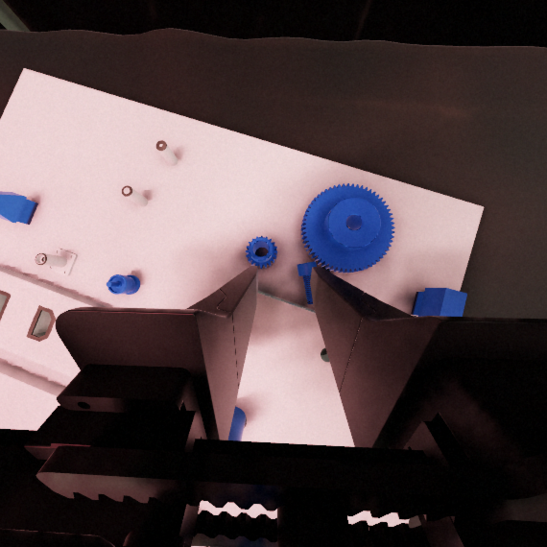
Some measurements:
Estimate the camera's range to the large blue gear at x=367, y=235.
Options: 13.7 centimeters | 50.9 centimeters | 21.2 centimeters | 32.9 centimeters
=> 13.7 centimeters
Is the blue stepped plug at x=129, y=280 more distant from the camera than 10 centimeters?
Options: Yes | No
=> Yes
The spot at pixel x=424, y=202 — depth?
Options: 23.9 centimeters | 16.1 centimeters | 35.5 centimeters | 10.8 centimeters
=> 16.1 centimeters
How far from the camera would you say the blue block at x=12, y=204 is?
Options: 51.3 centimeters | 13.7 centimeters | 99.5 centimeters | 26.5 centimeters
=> 13.7 centimeters
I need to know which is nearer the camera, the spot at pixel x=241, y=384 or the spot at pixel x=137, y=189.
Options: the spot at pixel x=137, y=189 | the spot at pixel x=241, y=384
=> the spot at pixel x=241, y=384
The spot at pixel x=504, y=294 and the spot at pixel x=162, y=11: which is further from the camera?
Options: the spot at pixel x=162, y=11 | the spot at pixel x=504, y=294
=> the spot at pixel x=162, y=11
